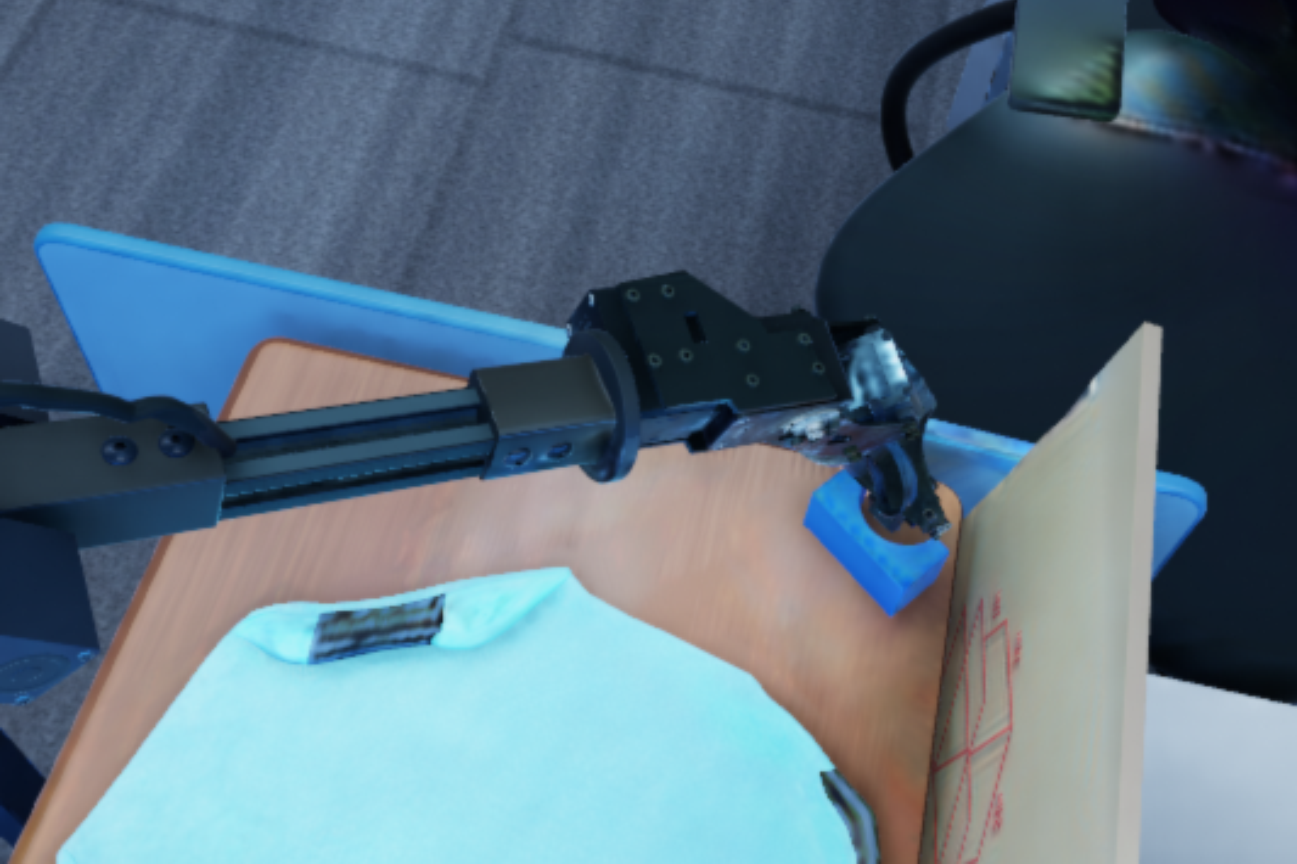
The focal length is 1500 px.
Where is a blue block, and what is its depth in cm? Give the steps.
Pixel: (918, 565)
Edge pixels: (822, 486), (924, 588)
Span in the image = sqrt((924 - 822)^2 + (588 - 486)^2) = 144 px
Actual span ≈ 6.3 cm
Distance from the camera = focal length * actual span / span in the image = 1500 * 6.3 / 144 = 65.6 cm
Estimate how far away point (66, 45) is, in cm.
167.0
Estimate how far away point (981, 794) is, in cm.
57.4
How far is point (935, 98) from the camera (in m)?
1.797
